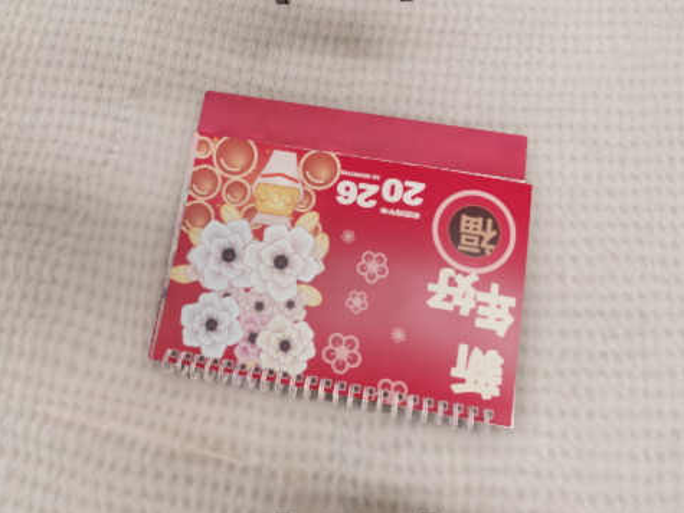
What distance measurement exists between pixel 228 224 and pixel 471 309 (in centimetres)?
15.0

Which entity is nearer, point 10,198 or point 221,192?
point 221,192

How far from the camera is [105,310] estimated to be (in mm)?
229

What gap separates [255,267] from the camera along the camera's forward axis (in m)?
0.213

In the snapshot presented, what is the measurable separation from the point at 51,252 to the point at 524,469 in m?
0.315

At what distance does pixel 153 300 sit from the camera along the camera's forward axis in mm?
228

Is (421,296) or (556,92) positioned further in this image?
(556,92)

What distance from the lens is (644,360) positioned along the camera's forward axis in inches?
7.70

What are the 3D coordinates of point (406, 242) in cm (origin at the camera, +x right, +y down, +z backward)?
(3.9, -0.7, -20.5)

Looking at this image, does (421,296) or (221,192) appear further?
(221,192)

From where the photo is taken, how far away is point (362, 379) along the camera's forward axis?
0.637 ft

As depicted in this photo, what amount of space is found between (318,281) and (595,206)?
0.182 meters

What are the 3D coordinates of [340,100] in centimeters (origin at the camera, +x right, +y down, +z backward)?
(0.1, -10.4, -24.8)

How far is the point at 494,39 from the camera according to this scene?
0.250m

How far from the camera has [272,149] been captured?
226 millimetres

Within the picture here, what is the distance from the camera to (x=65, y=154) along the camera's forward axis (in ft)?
0.837

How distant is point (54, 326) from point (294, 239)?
15.7 cm
